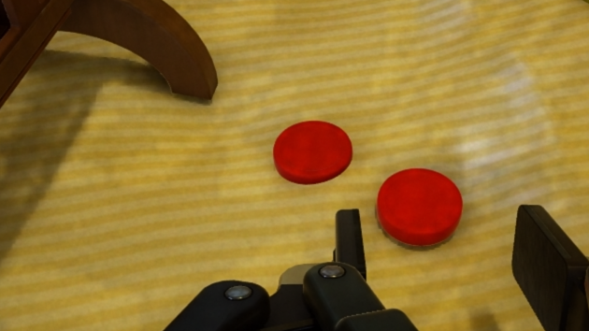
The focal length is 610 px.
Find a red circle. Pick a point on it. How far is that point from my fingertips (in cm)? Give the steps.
Where the fingertips would meet: pixel (435, 235), depth ~ 17.3 cm
Red circle: pixel (401, 210), depth ~ 22.6 cm
Ahead = object depth - fingertip depth = 22.6 - 17.3 = 5.3 cm
Right of the fingertips ~ -0.5 cm
Down from the fingertips ~ -0.5 cm
Total distance = sqrt(ahead**2 + right**2 + down**2) = sqrt(5.3**2 + (-0.5)**2 + (-0.5)**2) = 5.3 cm
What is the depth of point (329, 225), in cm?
22.8
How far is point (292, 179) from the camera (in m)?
0.239
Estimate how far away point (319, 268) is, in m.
0.126
